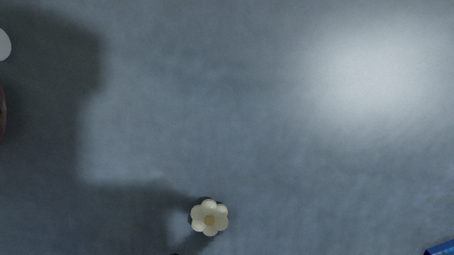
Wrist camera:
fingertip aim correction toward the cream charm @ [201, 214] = Left by 1.2 cm; up by 0.1 cm.
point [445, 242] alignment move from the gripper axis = Right by 12.1 cm; down by 2.2 cm.
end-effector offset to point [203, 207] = Left by 1.1 cm; up by 0.5 cm; forward by 2.8 cm.
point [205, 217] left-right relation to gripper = Left.
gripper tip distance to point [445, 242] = 12.7 cm.
